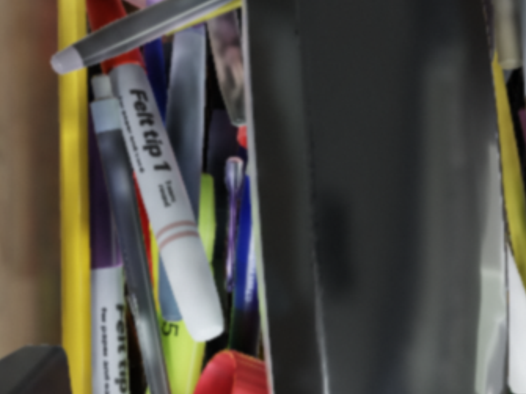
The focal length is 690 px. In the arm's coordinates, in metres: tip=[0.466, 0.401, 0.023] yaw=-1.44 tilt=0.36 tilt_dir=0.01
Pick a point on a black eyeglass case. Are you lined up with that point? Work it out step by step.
Black eyeglass case: pixel (355, 160)
Going straight down, the gripper lands at: (366, 278)
Offset right in the image ≈ -0.002 m
Offset up in the image ≈ 0.028 m
Image right, in the arm's axes = (cos(yaw), sin(yaw)) = (cos(-1.44), sin(-1.44)) = (0.130, -0.991)
Image up, in the arm's axes = (-sin(yaw), cos(yaw)) = (0.991, 0.130)
Move = offset right × image right + offset up × image up = -0.002 × (0.130, -0.991) + 0.028 × (0.991, 0.130) = (0.027, 0.006) m
Target = tip + move = (0.466, 0.401) + (0.027, 0.006) = (0.493, 0.407) m
Length of the move = √(0.027² + 0.006²) = 0.028 m
Lined up (within 0.02 m)? 0.028 ≥ 0.02, so no
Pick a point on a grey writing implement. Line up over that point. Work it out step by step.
Grey writing implement: pixel (104, 120)
Going straight down, the gripper lands at: (366, 278)
Offset right in the image ≈ -0.071 m
Offset up in the image ≈ 0.041 m
Image right, in the arm's axes = (cos(yaw), sin(yaw)) = (cos(-1.44), sin(-1.44)) = (0.130, -0.991)
Image up, in the arm's axes = (-sin(yaw), cos(yaw)) = (0.991, 0.130)
Move = offset right × image right + offset up × image up = -0.071 × (0.130, -0.991) + 0.041 × (0.991, 0.130) = (0.031, 0.076) m
Target = tip + move = (0.466, 0.401) + (0.031, 0.076) = (0.497, 0.477) m
Length of the move = √(0.031² + 0.076²) = 0.082 m
Lined up before the move (within 0.02 m)? 0.082 ≥ 0.02, so no
